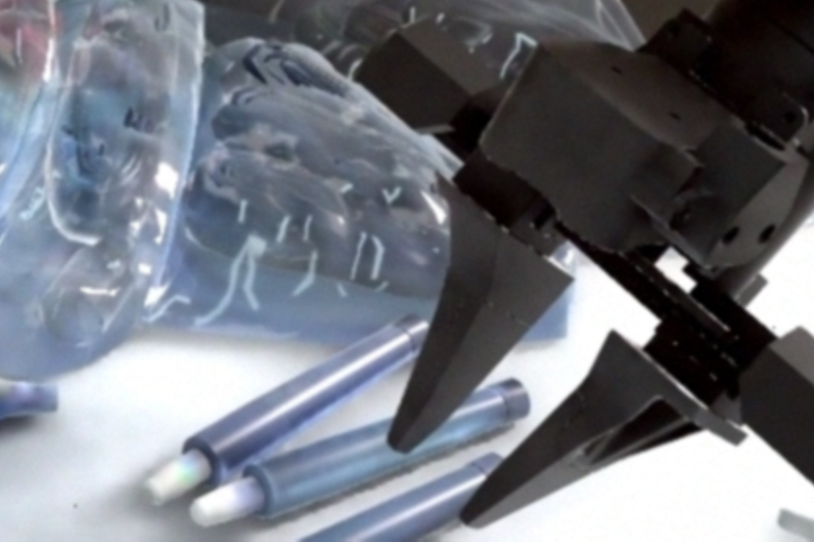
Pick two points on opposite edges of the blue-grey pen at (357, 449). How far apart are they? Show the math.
True span ~ 1.5 cm
Endpoints: (351, 430), (368, 479)
Span in the image = sqrt((368 - 351)**2 + (479 - 430)**2) = 52 px
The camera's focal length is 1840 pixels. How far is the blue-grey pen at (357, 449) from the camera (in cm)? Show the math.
Distance = focal length * true span / span in the image = 1840 * 1.5 / 52 = 53.1 cm
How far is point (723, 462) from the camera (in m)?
0.591
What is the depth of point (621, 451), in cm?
51.1
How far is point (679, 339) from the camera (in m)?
0.488
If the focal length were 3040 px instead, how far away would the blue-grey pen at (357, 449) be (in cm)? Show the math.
Distance = focal length * true span / span in the image = 3040 * 1.5 / 52 = 87.7 cm
